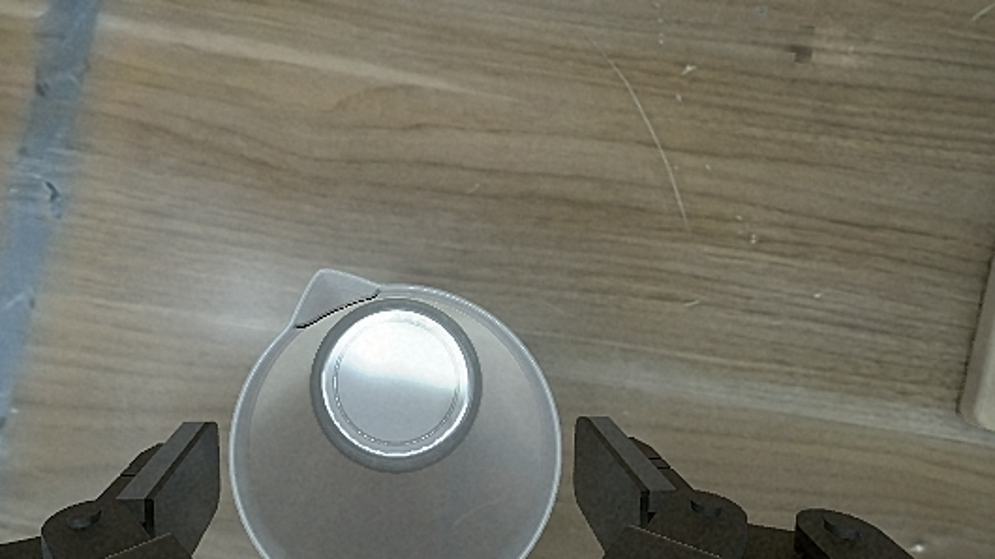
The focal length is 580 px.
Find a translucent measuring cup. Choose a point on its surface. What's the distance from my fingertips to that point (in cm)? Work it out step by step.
Where the fingertips would meet: at (398, 447), depth: about 14.6 cm
Translucent measuring cup: at (368, 402), depth: about 22.5 cm
Forward = object depth - fingertip depth = 22.5 - 14.6 = 7.9 cm
Right of the fingertips: about -1.3 cm
Down from the fingertips: about 0.9 cm
Total distance = sqrt(forward^2 + right^2 + down^2) = sqrt(7.9^2 + (-1.3)^2 + 0.9^2) = 8.1 cm
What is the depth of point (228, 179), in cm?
23.1
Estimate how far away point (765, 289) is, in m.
0.234
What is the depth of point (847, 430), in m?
0.232
